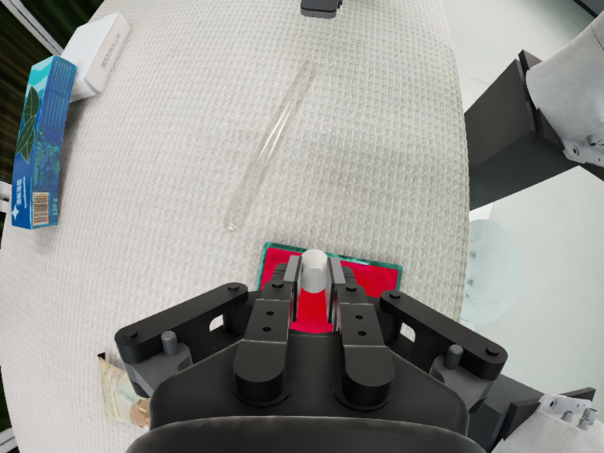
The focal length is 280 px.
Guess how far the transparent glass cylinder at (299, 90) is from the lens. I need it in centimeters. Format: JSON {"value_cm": 24.6}
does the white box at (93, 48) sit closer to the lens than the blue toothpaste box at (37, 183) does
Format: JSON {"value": false}
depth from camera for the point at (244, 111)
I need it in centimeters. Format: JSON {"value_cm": 26.5}
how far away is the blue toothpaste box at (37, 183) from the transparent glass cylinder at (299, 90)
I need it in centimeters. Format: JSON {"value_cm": 30.8}
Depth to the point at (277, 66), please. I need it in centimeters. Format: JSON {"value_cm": 27.4}
